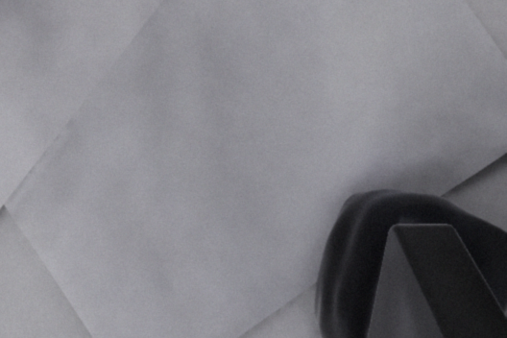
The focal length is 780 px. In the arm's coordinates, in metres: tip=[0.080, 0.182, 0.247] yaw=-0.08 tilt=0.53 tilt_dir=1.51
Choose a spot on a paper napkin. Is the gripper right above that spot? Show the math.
Paper napkin: pixel (361, 11)
Spot straight below the gripper: (159, 195)
Gap right in the picture ≈ 0.067 m
Gap up in the picture ≈ 0.062 m
Picture right, in the arm's axes = (cos(yaw), sin(yaw)) = (cos(-0.08), sin(-0.08)) = (0.997, -0.080)
Picture up, in the arm's axes = (-sin(yaw), cos(yaw)) = (0.080, 0.997)
Move = gap right × picture right + gap up × picture up = 0.067 × (0.997, -0.080) + 0.062 × (0.080, 0.997) = (0.072, 0.056) m
New position = tip + move = (0.080, 0.182) + (0.072, 0.056) = (0.152, 0.238) m
Distance to move = √(0.072² + 0.056²) = 0.091 m
Lined up (within 0.02 m)? 0.091 ≥ 0.02, so no
